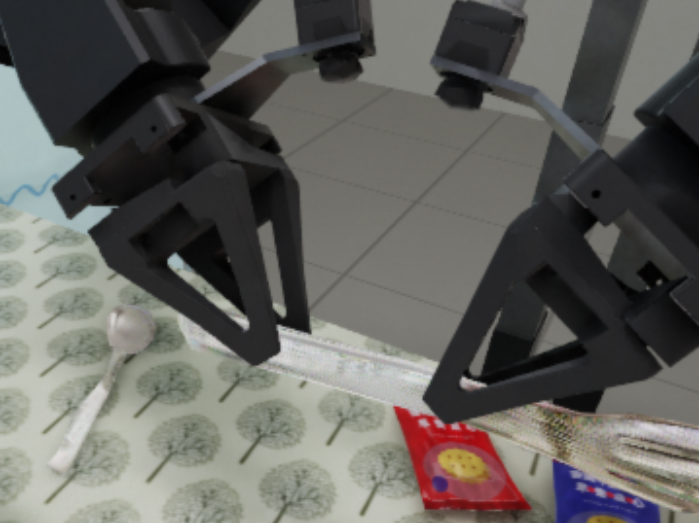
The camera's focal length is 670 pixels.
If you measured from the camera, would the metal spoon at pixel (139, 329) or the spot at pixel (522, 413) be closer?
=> The spot at pixel (522, 413).
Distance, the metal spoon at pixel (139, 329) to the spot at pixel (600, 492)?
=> Around 36.9cm.
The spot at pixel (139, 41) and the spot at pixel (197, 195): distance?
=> Around 6.4cm.
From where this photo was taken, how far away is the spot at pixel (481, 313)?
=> Around 24.1cm.
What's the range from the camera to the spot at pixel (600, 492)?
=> Around 42.8cm.
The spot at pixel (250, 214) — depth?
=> Around 26.9cm.
